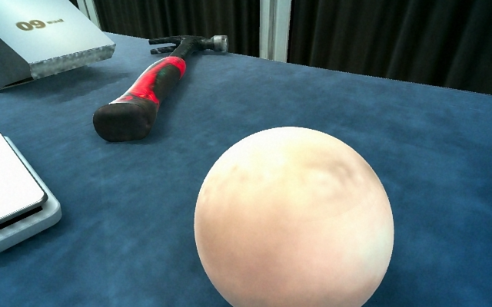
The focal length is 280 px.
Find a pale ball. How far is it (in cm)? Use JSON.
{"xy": [257, 205], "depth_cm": 6.6}
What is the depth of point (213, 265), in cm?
7.4
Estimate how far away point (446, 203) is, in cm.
14.3
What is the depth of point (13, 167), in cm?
13.9
